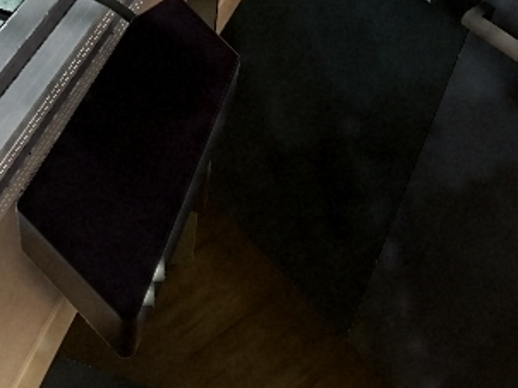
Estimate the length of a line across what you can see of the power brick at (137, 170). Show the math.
True size ≈ 6.3 cm
Opposite edges: (55, 139), (197, 194)
Size in the image = √((197 − 55)² + (194 − 139)²) = 152 px
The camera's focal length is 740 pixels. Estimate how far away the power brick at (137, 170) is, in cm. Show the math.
Depth = focal length × true size ÷ size in the image = 740 × 6.3 ÷ 152 = 30.7 cm
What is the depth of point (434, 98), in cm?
64.5
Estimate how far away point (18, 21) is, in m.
0.35
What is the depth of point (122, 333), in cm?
25.9
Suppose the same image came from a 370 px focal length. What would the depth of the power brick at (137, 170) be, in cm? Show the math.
Depth = focal length × true size ÷ size in the image = 370 × 6.3 ÷ 152 = 15.3 cm
